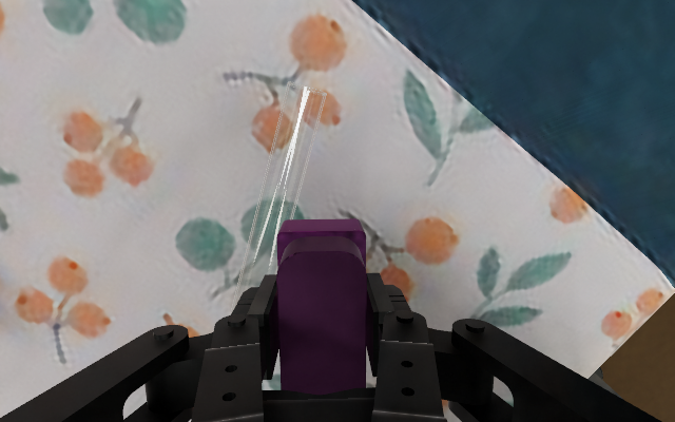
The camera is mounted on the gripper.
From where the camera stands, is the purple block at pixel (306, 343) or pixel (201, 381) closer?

Pixel (201, 381)

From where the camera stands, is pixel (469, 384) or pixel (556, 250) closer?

Pixel (469, 384)

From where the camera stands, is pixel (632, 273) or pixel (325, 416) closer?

Pixel (325, 416)

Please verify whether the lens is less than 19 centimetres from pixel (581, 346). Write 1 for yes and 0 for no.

0

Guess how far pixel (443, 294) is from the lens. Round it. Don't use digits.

Twenty-three centimetres

